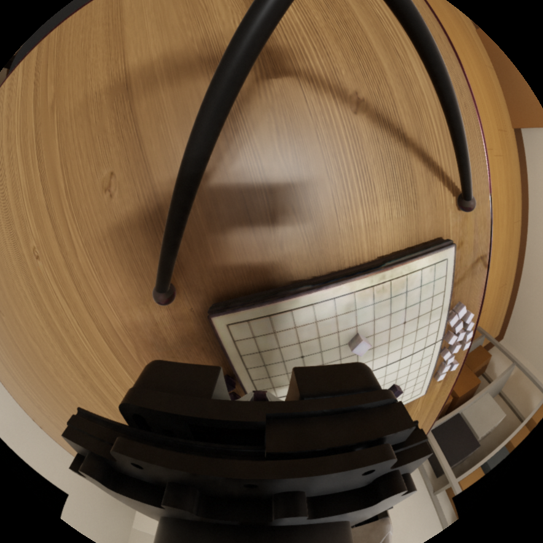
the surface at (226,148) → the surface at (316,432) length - 134 millimeters.
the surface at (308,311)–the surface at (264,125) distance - 117 millimeters.
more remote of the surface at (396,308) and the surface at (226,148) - The surface at (396,308).
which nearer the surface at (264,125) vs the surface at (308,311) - The surface at (264,125).
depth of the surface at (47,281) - 134 millimeters.
